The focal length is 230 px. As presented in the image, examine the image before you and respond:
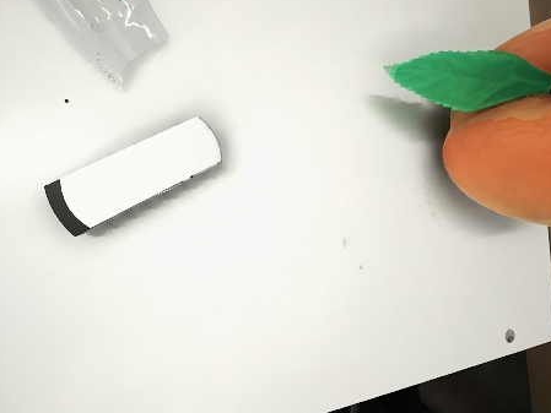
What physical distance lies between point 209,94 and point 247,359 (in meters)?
0.104

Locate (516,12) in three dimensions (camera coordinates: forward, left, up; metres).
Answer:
(0.159, -0.131, 0.112)

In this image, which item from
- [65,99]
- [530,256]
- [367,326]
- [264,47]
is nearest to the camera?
[65,99]

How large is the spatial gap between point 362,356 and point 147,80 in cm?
14.4

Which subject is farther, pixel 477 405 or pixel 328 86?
pixel 477 405

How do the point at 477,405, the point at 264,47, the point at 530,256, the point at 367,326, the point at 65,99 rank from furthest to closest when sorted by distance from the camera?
1. the point at 477,405
2. the point at 530,256
3. the point at 367,326
4. the point at 264,47
5. the point at 65,99

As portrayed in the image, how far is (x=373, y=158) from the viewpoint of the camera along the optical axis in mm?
118

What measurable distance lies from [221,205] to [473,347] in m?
0.148

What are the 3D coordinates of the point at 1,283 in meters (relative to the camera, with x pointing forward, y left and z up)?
(0.058, 0.085, -0.024)

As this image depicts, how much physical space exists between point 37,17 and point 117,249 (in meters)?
0.081

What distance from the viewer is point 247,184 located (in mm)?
92

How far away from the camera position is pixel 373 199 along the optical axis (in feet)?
0.386

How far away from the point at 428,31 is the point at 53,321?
204mm

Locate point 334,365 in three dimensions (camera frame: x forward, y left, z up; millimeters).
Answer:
(109, -22, -67)

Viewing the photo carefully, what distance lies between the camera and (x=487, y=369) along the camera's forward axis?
1033mm

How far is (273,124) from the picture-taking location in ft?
0.315

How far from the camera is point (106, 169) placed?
6.2 centimetres

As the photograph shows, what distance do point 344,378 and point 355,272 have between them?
45 mm

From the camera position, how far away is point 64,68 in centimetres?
6.3

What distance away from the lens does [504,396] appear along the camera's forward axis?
100.0 centimetres

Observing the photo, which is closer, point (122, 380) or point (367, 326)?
point (122, 380)

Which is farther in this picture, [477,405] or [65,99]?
[477,405]

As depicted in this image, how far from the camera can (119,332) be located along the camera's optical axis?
0.073 m
